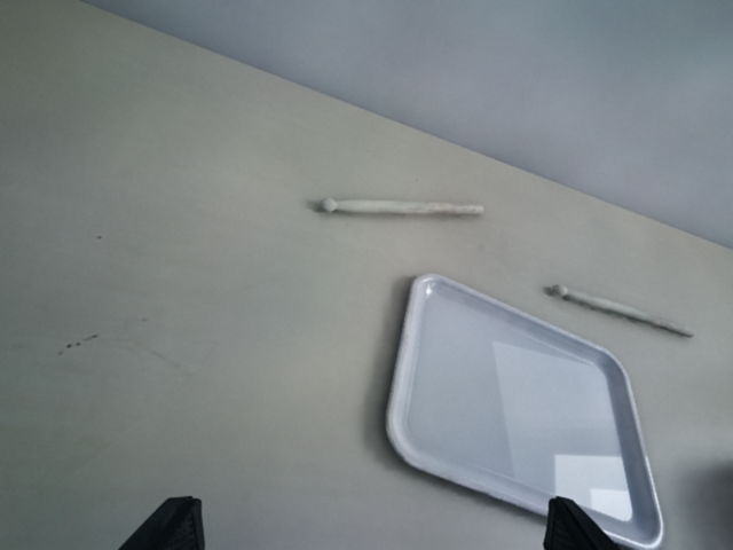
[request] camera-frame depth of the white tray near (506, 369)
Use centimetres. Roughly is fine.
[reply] 39 centimetres
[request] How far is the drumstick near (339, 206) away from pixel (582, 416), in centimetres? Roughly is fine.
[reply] 32 centimetres
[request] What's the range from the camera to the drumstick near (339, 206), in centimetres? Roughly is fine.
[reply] 43 centimetres
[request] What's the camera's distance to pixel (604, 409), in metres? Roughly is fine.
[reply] 0.40 metres
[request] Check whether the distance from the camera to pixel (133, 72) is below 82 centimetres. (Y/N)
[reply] Y
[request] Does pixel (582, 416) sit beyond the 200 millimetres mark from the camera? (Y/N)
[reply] Y
